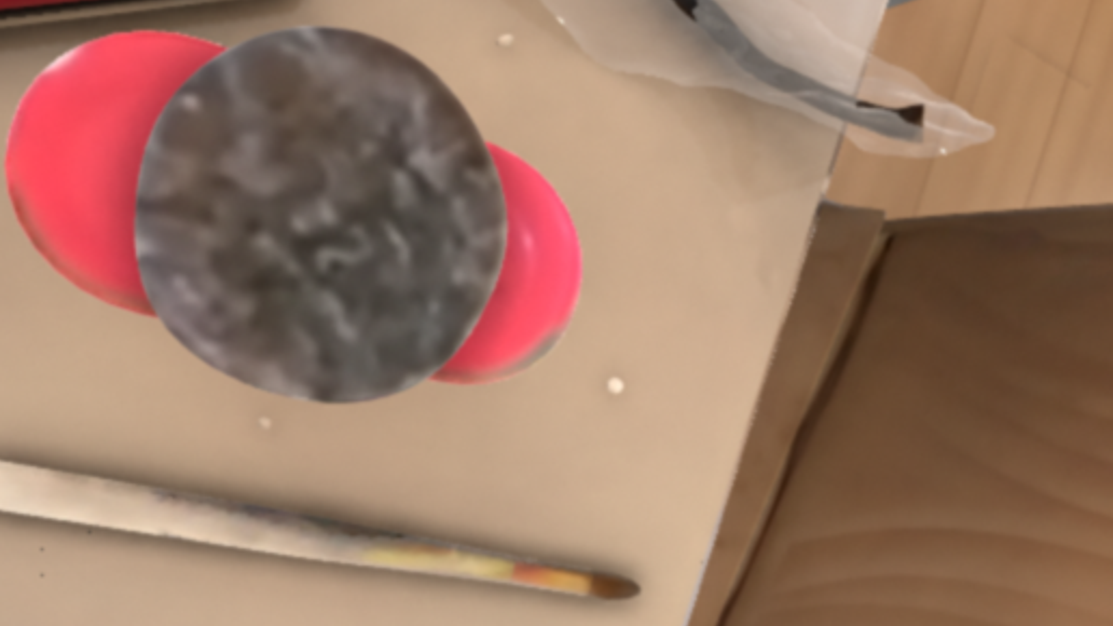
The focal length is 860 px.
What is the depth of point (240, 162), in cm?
14.6
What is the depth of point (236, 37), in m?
0.251
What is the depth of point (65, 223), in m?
0.145
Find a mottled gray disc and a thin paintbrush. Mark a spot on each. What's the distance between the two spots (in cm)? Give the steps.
Mottled gray disc: at (391, 242), depth ≈ 15.6 cm
Thin paintbrush: at (169, 508), depth ≈ 25.0 cm
Difference across the image ≈ 10.8 cm
Depth difference = 25.0 - 15.6 = 9.4 cm
Straight-line distance = √(difference across the image² + depth difference²) = √(10.8² + 9.4²) = 14.3 cm
